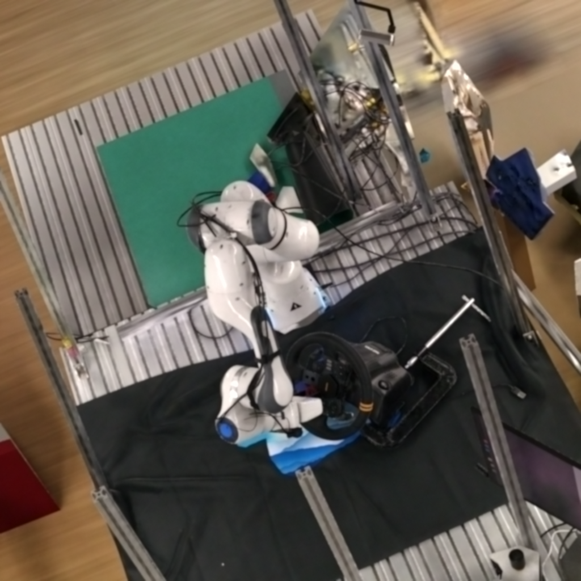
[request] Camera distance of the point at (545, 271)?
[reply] 552 cm.
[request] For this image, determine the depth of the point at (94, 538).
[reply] 535 cm.
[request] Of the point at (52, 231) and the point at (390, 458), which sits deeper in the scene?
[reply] The point at (52, 231).
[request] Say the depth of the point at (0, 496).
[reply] 529 cm.
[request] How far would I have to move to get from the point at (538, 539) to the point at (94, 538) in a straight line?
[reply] 167 cm.
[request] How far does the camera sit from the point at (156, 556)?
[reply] 441 cm.
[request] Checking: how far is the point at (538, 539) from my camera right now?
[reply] 419 cm.
